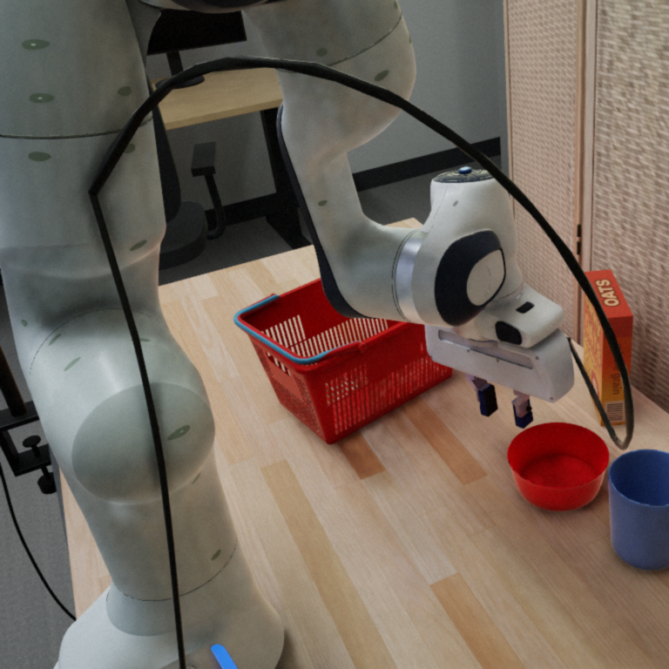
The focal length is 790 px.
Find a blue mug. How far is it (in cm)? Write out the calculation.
Pixel: (640, 512)
Endpoints: (662, 451), (662, 569)
Size in the image = 569 - 451 = 118 px
True size: about 12.4 cm
Distance from the camera = focal length * true size / size in the image = 790 * 12.4 / 118 = 83.0 cm
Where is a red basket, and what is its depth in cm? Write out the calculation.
Pixel: (386, 380)
Endpoints: (307, 283), (383, 415)
Size in the image = sqrt((383 - 307)^2 + (415 - 283)^2) = 152 px
True size: about 22.8 cm
Distance from the camera = focal length * true size / size in the image = 790 * 22.8 / 152 = 118.5 cm
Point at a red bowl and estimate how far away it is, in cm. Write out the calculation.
Pixel: (541, 469)
Endpoints: (510, 466), (606, 466)
Size in the image = 606 - 510 = 96 px
True size: about 11.5 cm
Distance from the camera = focal length * true size / size in the image = 790 * 11.5 / 96 = 94.6 cm
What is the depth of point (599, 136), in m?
1.051
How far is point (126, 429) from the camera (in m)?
0.500
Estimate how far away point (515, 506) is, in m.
0.945
